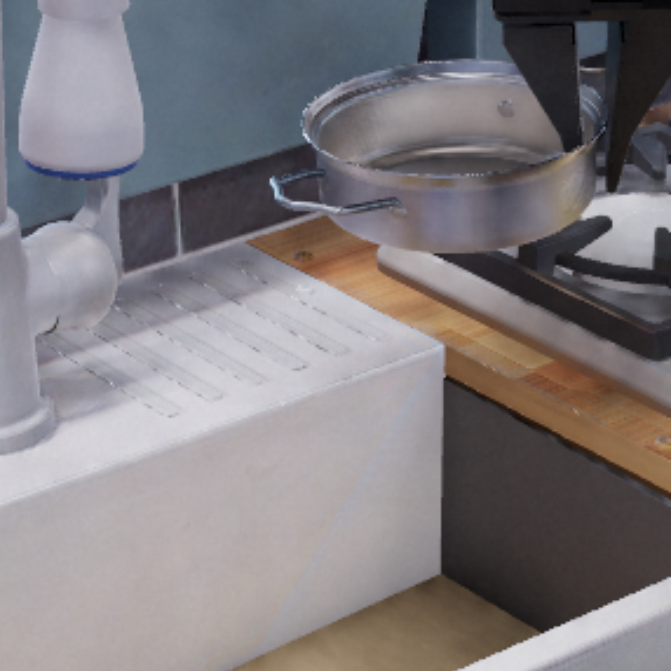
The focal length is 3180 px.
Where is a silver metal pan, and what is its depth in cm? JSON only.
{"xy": [430, 156], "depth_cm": 107.1}
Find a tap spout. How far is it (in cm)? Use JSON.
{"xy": [92, 73], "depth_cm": 88.8}
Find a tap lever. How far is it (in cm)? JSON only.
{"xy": [80, 306], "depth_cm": 105.0}
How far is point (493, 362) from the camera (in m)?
1.09
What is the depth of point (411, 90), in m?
1.07
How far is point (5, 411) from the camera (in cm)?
104.0
